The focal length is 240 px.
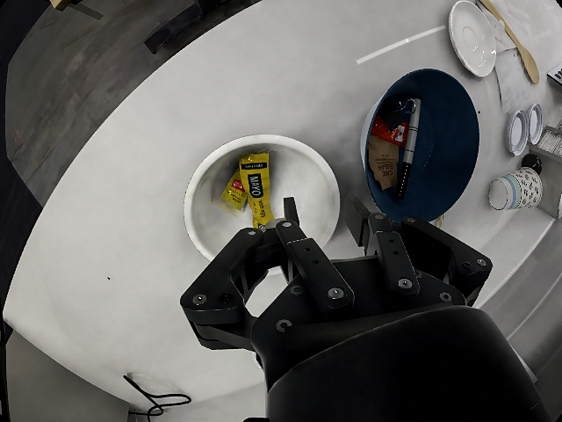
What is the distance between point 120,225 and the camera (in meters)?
0.26

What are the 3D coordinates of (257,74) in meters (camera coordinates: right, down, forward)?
(-0.023, -0.138, 0.213)

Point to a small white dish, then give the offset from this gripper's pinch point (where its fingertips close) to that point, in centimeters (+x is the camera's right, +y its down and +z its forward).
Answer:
(473,29), offset (26.3, -27.1, 2.7)

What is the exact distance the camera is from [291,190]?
27.4 cm

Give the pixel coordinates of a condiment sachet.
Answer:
(234,191)

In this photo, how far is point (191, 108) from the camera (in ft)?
0.71

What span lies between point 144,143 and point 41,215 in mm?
217

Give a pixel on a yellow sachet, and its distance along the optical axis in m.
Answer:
(251, 163), 0.230 m

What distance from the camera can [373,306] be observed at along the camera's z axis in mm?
74

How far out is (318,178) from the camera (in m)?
0.24

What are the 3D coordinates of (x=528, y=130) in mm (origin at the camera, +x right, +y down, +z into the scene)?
(507, -165, 279)

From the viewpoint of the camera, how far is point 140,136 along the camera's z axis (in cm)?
21.7

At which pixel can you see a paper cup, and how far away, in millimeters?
(515,192), 285 millimeters

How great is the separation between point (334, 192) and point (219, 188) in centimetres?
12.3

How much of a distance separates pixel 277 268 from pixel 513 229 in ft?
1.92

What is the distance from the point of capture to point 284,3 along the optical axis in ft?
0.59

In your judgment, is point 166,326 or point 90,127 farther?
point 90,127

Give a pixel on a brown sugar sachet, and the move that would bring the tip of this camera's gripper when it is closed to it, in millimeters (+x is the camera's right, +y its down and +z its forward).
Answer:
(383, 156), offset (95, -62, 92)

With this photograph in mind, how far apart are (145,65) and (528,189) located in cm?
135.9

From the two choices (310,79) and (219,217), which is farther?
(219,217)

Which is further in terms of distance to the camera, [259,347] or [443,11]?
[443,11]

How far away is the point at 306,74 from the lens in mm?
220
